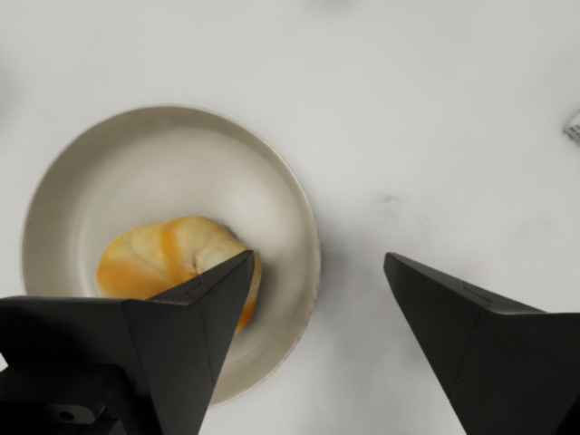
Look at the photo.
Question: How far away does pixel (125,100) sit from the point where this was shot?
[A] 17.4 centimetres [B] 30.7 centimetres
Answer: A

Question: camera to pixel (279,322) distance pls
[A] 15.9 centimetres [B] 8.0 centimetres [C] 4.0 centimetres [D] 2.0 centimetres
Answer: A

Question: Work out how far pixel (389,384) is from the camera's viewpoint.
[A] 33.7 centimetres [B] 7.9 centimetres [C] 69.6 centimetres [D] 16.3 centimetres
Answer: D

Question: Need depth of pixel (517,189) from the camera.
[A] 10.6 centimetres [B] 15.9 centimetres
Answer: B

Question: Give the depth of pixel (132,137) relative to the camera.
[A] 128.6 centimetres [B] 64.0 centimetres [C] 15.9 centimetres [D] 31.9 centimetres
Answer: C

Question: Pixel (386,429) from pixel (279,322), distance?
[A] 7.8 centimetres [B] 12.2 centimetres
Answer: B

